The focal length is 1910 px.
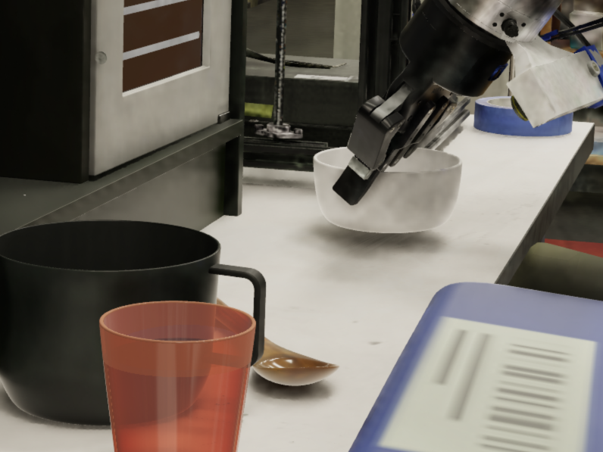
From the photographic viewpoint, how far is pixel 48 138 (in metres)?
1.25

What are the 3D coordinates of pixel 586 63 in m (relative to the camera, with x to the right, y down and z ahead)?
(0.206, -0.117, 1.383)

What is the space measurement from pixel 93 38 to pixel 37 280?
0.960ft

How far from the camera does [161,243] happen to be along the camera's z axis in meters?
1.10

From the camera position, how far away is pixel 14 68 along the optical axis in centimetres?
125.2

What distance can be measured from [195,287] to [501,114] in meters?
1.01

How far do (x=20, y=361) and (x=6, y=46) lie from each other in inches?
12.00

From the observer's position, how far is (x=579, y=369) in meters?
0.59

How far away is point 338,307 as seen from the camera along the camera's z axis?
127.9 cm

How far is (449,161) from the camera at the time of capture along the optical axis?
150.8cm

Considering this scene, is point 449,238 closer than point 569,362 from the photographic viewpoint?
No

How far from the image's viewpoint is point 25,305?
1.00 m

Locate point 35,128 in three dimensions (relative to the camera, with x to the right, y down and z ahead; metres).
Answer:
(-0.175, -0.064, 1.256)

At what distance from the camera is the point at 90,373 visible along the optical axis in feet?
3.29

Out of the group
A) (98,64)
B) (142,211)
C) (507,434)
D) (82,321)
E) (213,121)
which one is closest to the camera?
(507,434)

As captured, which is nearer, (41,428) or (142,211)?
(41,428)

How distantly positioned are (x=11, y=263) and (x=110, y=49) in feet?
0.99
